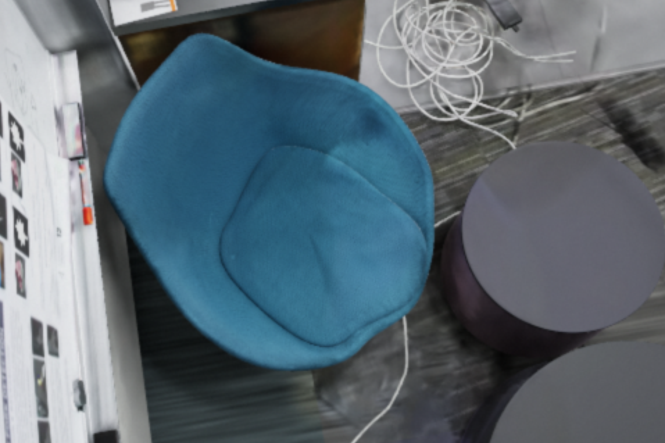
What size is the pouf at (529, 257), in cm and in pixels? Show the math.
Physical size ≈ 61.6 cm
Edges: (450, 306), (646, 186)
Size in pixels = √((646 − 450)² + (306 − 186)²) = 230 px
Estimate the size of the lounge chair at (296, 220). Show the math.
Physical size ≈ 85.4 cm
Edges: (151, 75), (397, 320)
Size in pixels = √((397 − 151)² + (320 − 75)²) = 347 px
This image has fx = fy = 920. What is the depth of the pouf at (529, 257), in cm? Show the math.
Depth = focal length × physical size ÷ size in pixels = 920 × 61.6 ÷ 230 = 246.4 cm
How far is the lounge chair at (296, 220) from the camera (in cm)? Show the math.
Depth = focal length × physical size ÷ size in pixels = 920 × 85.4 ÷ 347 = 226.4 cm
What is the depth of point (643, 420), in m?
2.142
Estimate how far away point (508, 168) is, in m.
2.354
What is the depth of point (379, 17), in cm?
297.1
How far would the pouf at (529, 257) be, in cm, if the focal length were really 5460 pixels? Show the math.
Depth = focal length × physical size ÷ size in pixels = 5460 × 61.6 ÷ 230 = 1462.3 cm
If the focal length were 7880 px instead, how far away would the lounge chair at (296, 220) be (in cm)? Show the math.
Depth = focal length × physical size ÷ size in pixels = 7880 × 85.4 ÷ 347 = 1939.3 cm
